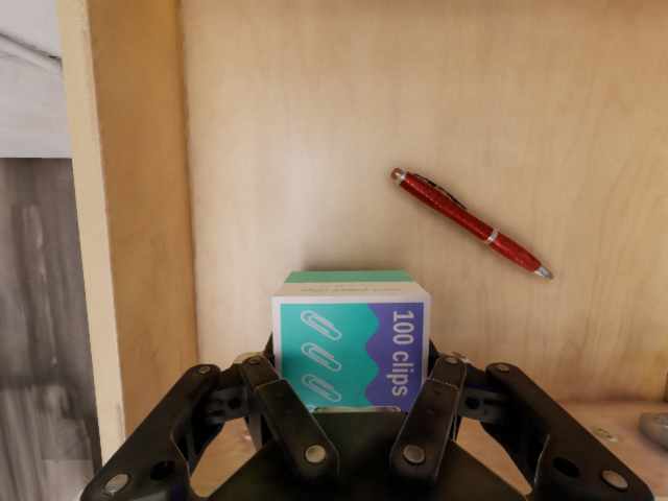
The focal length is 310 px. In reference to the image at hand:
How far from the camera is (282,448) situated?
0.283 ft

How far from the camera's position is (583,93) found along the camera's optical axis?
8.23 inches

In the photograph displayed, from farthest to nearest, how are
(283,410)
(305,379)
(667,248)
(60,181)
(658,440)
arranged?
(60,181) → (667,248) → (658,440) → (305,379) → (283,410)

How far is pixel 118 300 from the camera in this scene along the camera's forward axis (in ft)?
0.475

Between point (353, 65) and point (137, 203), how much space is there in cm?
15.8

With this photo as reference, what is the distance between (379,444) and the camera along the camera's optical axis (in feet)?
0.301

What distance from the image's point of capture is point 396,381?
0.462ft

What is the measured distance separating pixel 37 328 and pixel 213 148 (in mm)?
1176

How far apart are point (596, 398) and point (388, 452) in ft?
0.805

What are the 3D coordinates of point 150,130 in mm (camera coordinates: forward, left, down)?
(169, 100, -65)

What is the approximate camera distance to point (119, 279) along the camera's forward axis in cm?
14.5

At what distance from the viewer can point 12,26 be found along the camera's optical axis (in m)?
0.209

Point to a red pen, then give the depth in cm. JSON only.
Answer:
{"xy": [504, 247], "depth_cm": 20.9}

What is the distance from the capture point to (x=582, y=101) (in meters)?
0.210

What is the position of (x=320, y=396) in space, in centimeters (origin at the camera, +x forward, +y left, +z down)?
(14.2, 0.6, 6.7)

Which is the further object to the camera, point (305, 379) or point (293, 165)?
point (293, 165)

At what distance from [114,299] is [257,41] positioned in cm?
17.9

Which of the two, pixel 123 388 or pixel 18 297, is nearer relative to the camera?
pixel 123 388
